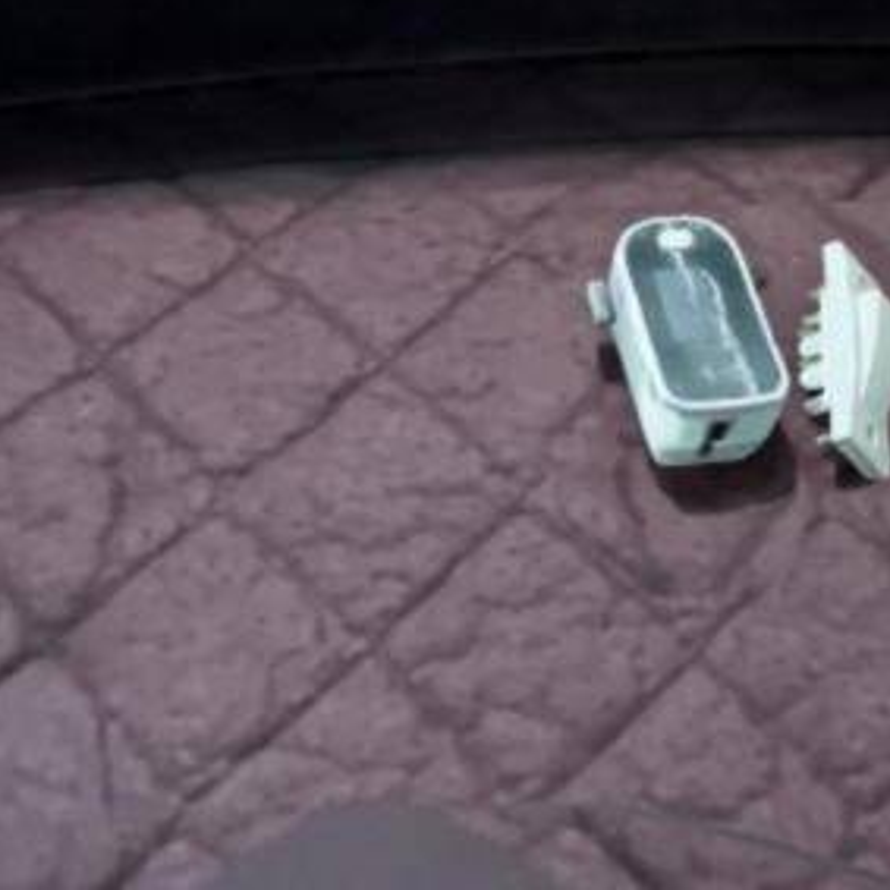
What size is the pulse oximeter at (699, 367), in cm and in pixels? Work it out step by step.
Actual span ≈ 6.0 cm
Opposite edges: (643, 223), (734, 458)
Span in pixels = sqrt((734 - 643)^2 + (458 - 223)^2) = 252 px
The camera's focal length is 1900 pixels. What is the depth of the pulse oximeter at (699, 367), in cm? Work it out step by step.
Depth = focal length * actual span / span in pixels = 1900 * 6.0 / 252 = 45.2 cm
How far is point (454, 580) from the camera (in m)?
0.432
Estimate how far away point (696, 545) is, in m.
0.437
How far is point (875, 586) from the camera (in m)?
0.429
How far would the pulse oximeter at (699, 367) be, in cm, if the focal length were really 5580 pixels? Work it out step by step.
Depth = focal length * actual span / span in pixels = 5580 * 6.0 / 252 = 132.9 cm
